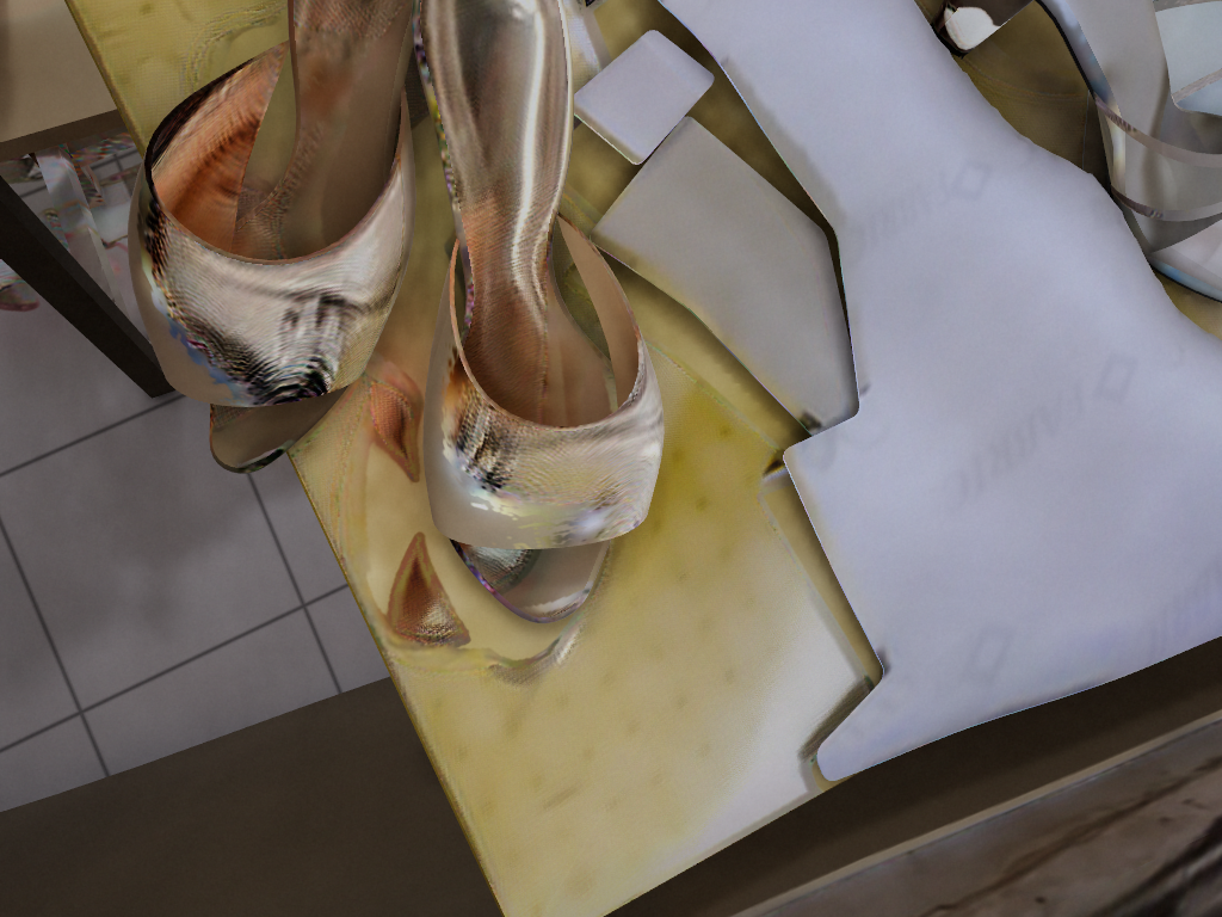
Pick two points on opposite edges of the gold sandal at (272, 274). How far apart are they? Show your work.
Real span ≈ 16.9 cm
Opposite edges: (272, 46), (272, 462)
Span in the image = 462 - 46 = 416 px
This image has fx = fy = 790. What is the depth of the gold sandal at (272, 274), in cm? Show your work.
Depth = focal length × real span / span in the image = 790 × 16.9 / 416 = 32.1 cm
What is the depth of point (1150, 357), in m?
0.372
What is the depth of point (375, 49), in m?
0.318
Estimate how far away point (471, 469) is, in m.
0.310
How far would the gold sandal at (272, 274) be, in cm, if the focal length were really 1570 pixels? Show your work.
Depth = focal length × real span / span in the image = 1570 × 16.9 / 416 = 63.8 cm
